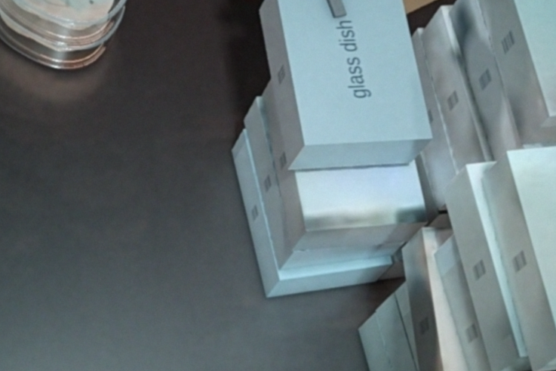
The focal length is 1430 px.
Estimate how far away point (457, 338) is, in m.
1.403
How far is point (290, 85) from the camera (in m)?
1.463
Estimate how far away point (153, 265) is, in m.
1.634
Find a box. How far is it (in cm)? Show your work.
Position in the image: (342, 106)
Opposite edges: (272, 84), (414, 58)
Apparent size = sqrt((414 - 272)**2 + (84 - 58)**2) = 144 px
True size ~ 15.2 cm
Distance from the camera = focal length * true size / apparent size = 1430 * 15.2 / 144 = 150.9 cm
